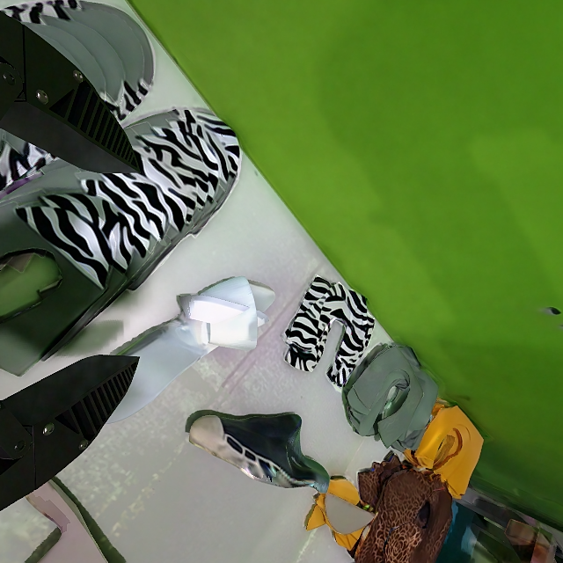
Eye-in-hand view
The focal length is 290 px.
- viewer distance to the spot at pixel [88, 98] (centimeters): 11.2
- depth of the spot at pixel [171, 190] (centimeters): 38.2
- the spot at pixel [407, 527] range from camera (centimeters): 48.8
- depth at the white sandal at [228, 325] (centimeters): 34.6
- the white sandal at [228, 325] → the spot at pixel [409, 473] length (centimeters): 45.0
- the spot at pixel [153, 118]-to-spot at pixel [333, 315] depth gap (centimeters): 10.5
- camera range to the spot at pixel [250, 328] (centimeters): 34.5
